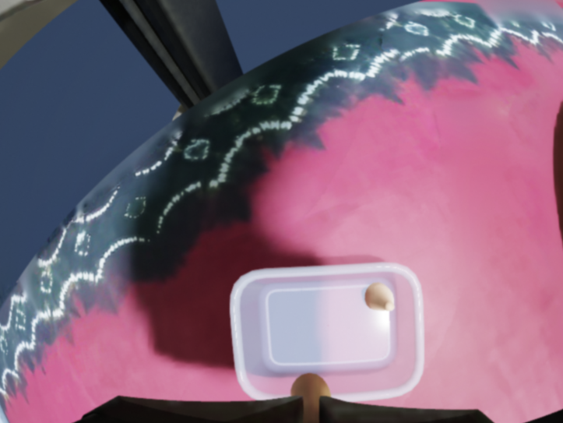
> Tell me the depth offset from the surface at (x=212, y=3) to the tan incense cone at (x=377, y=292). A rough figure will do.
About -0.22 m
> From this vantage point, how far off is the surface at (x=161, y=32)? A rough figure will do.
About 0.33 m
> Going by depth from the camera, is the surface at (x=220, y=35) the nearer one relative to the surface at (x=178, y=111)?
Yes
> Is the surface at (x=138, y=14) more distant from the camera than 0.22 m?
Yes
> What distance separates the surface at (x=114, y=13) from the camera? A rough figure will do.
About 0.30 m
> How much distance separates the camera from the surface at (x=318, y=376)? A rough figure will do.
About 0.11 m
